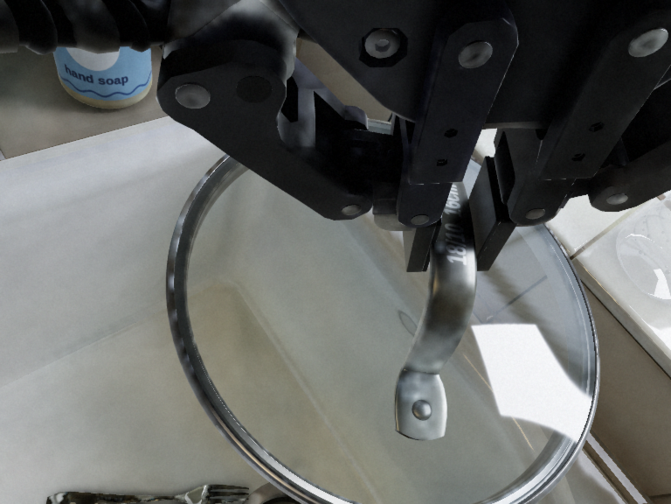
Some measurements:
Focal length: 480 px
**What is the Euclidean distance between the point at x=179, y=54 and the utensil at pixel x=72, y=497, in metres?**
0.484m

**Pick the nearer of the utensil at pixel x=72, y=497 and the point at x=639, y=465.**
the point at x=639, y=465

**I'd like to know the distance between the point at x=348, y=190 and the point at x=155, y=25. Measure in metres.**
0.051m

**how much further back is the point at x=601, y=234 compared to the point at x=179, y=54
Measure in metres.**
0.232m

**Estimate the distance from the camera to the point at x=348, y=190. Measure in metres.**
0.112m

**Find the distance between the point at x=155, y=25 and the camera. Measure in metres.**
0.089m

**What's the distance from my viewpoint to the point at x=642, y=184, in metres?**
0.110m

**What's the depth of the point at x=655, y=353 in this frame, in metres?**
0.275m

